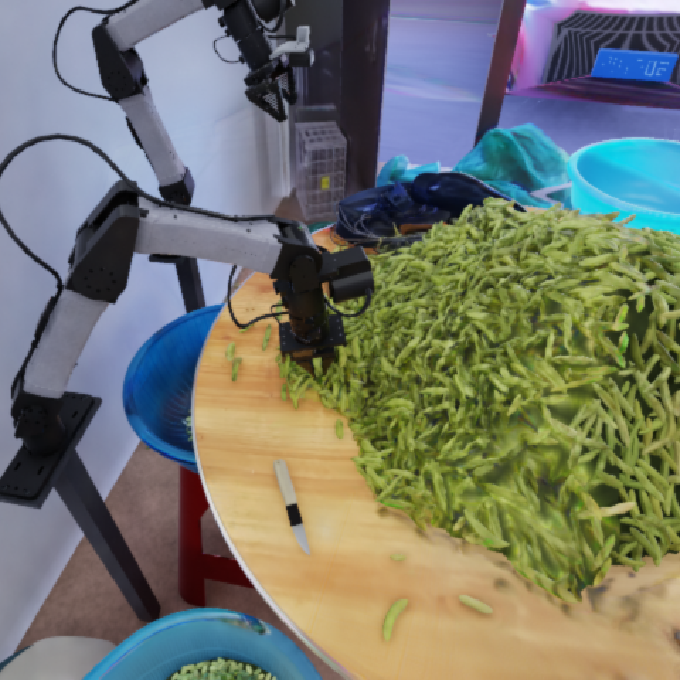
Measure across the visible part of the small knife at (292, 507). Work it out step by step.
True size ≈ 14.9 cm
Edges: (278, 460), (306, 553)
Apparent size = √((306 - 278)² + (553 - 460)²) = 97 px
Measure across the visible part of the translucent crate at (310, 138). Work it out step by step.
True size ≈ 45.6 cm
Edges: (320, 121), (322, 217)
Apparent size = √((322 - 320)² + (217 - 121)²) = 96 px
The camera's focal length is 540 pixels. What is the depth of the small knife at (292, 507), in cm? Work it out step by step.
Depth = focal length × true size / apparent size = 540 × 14.9 / 97 = 82.9 cm
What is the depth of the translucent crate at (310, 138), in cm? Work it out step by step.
Depth = focal length × true size / apparent size = 540 × 45.6 / 96 = 256.5 cm
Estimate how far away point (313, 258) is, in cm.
70.8
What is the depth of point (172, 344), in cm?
116.8
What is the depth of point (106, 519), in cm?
106.3
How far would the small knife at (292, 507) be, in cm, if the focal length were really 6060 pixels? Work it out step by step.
Depth = focal length × true size / apparent size = 6060 × 14.9 / 97 = 930.9 cm
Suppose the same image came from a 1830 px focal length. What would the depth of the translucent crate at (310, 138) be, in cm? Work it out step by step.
Depth = focal length × true size / apparent size = 1830 × 45.6 / 96 = 869.2 cm
